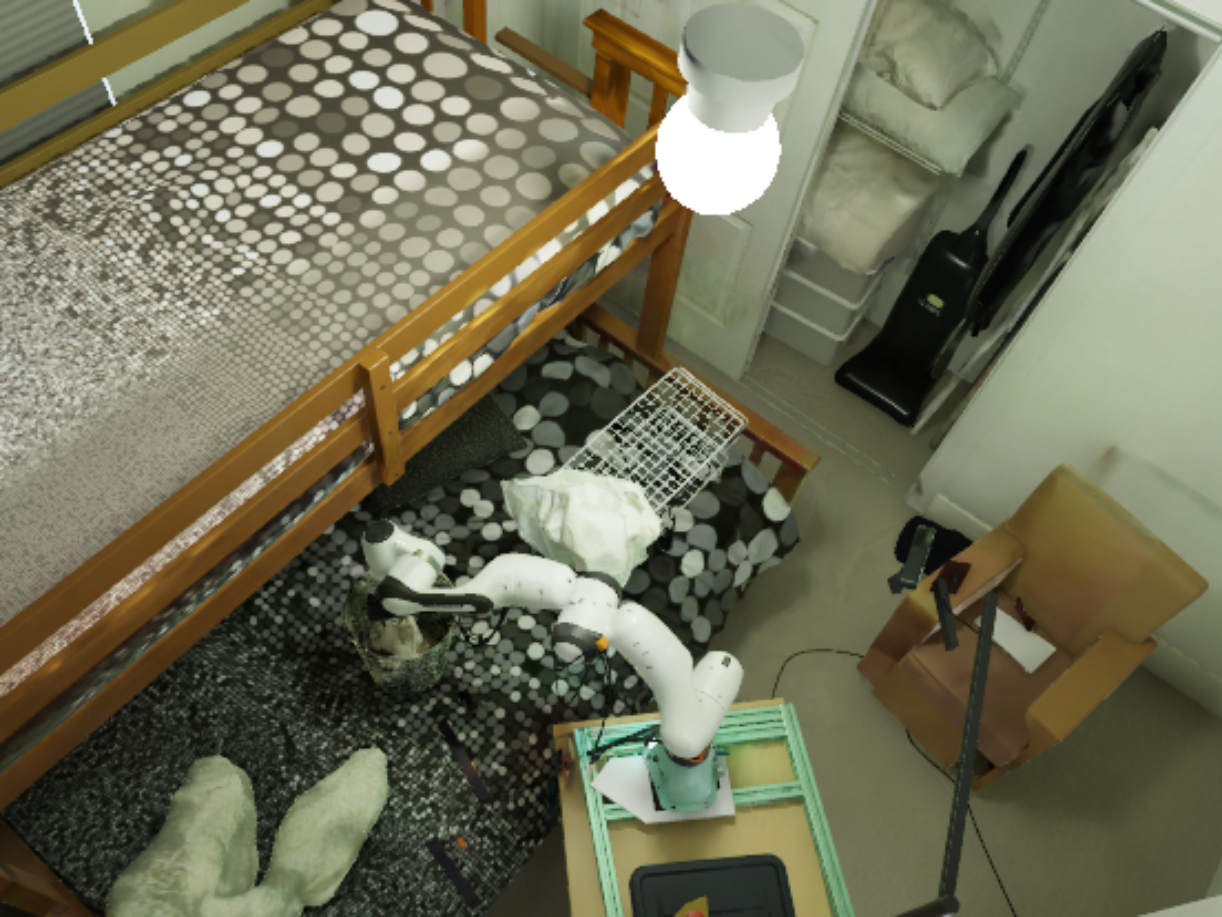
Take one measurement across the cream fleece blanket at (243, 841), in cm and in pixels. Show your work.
Physical size: about 41.5 cm
Endpoints: (173, 795), (329, 899)
Apparent size = sqrt((329 - 173)^2 + (899 - 795)^2) = 187 px
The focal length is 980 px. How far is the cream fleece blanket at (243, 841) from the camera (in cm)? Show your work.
Depth = focal length * physical size / apparent size = 980 * 41.5 / 187 = 217.5 cm
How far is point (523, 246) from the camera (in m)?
1.922
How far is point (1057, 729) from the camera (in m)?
2.782
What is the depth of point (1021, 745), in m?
2.932
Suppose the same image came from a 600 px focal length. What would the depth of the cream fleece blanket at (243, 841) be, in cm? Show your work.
Depth = focal length * physical size / apparent size = 600 * 41.5 / 187 = 133.2 cm
